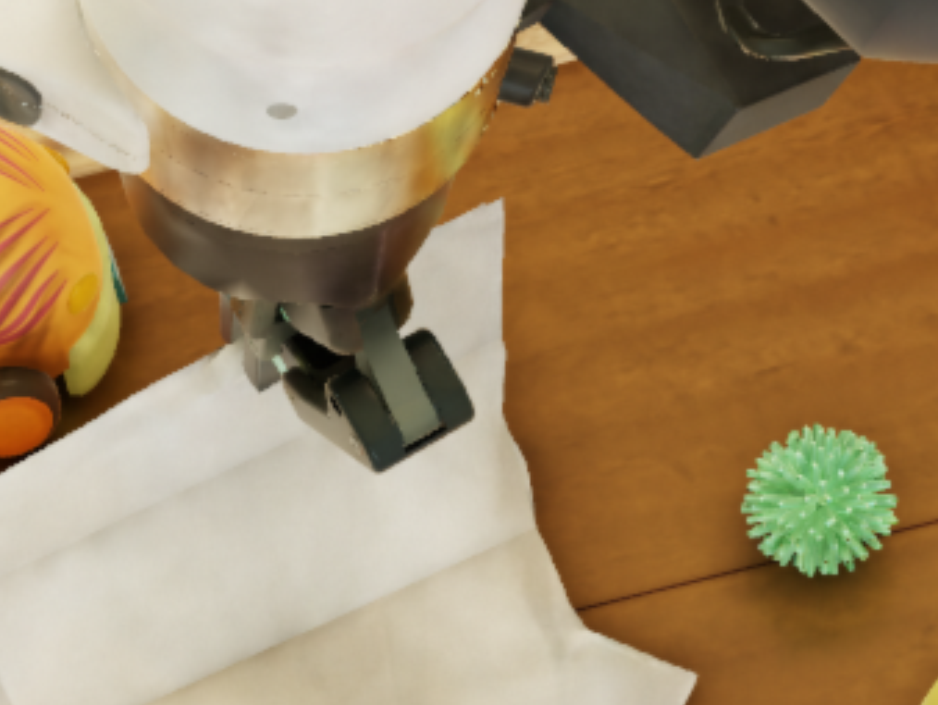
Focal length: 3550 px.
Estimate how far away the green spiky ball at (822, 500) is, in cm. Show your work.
Physical size ~ 3.7 cm
Opposite edges: (749, 522), (890, 480)
Apparent size = sqrt((890 - 749)**2 + (522 - 480)**2) = 147 px
Depth = focal length * physical size / apparent size = 3550 * 3.7 / 147 = 89.4 cm
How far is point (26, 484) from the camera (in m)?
0.915
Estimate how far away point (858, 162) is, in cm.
101.3
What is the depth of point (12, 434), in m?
0.995
